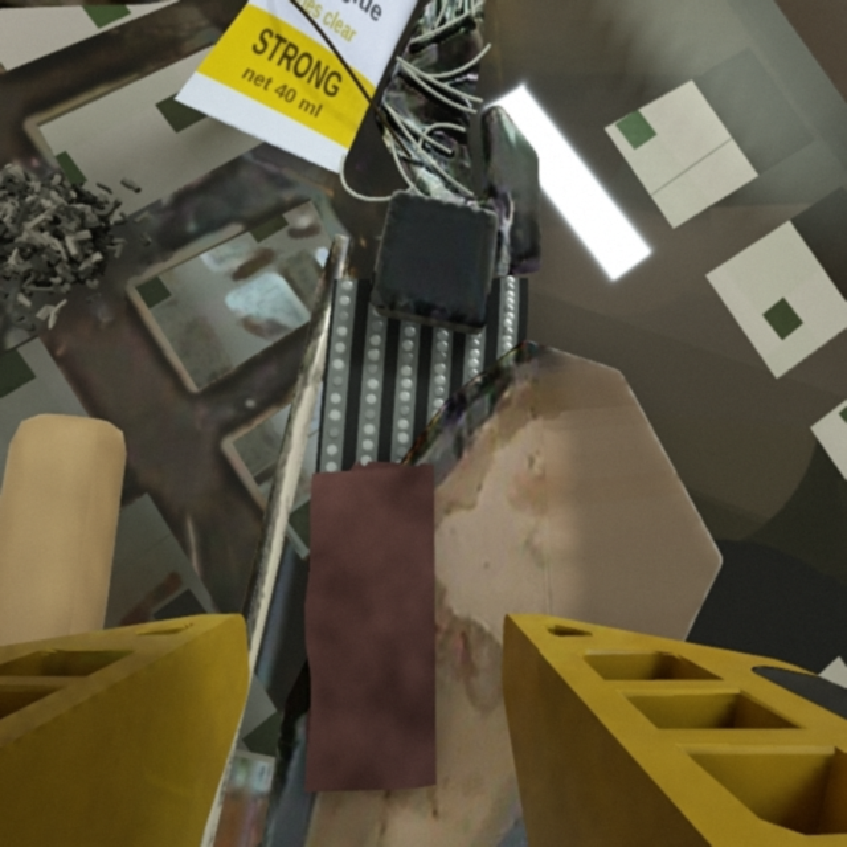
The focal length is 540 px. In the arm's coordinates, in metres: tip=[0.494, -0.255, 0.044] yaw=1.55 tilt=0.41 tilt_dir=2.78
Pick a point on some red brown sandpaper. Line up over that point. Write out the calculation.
Red brown sandpaper: at (347, 745)
Where the gripper would land: (362, 595)
Offset right in the image: about -0.002 m
Offset up in the image: about -0.032 m
Image right, in the arm's axes = (cos(yaw), sin(yaw)) = (cos(1.55), sin(1.55)) = (0.021, 1.000)
Image up, in the arm's axes = (-sin(yaw), cos(yaw)) = (-1.000, 0.021)
Move = offset right * image right + offset up * image up = -0.002 * (0.021, 1.000) + (-0.032) * (-1.000, 0.021) = (0.032, -0.003) m
New position = tip + move = (0.494, -0.255) + (0.032, -0.003) = (0.526, -0.258) m
Distance to move = sqrt(0.032^2 + (-0.003)^2) = 0.032 m
Lined up to begin with (within 0.02 m)? 0.032 >= 0.02, so no
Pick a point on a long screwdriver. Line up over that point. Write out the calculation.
Long screwdriver: at (306, 389)
Where the gripper would land: (362, 595)
Offset right in the image: about -0.014 m
Offset up in the image: about 0.051 m
Image right, in the arm's axes = (cos(yaw), sin(yaw)) = (cos(1.55), sin(1.55)) = (0.021, 1.000)
Image up, in the arm's axes = (-sin(yaw), cos(yaw)) = (-1.000, 0.021)
Move = offset right * image right + offset up * image up = -0.014 * (0.021, 1.000) + 0.051 * (-1.000, 0.021) = (-0.051, -0.013) m
New position = tip + move = (0.494, -0.255) + (-0.051, -0.013) = (0.443, -0.268) m
Distance to move = sqrt((-0.051)^2 + (-0.013)^2) = 0.053 m
Lined up to begin with (within 0.02 m)? 0.053 >= 0.02, so no
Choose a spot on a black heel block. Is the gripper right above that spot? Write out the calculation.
Black heel block: at (429, 253)
Where the gripper would land: (362, 595)
Offset right in the image: about 0.015 m
Offset up in the image: about 0.082 m
Image right, in the arm's axes = (cos(yaw), sin(yaw)) = (cos(1.55), sin(1.55)) = (0.021, 1.000)
Image up, in the arm's axes = (-sin(yaw), cos(yaw)) = (-1.000, 0.021)
Move = offset right * image right + offset up * image up = 0.015 * (0.021, 1.000) + 0.082 * (-1.000, 0.021) = (-0.082, 0.017) m
New position = tip + move = (0.494, -0.255) + (-0.082, 0.017) = (0.412, -0.238) m
Distance to move = sqrt((-0.082)^2 + 0.017^2) = 0.084 m
Lined up (within 0.02 m)? 0.084 >= 0.02, so no
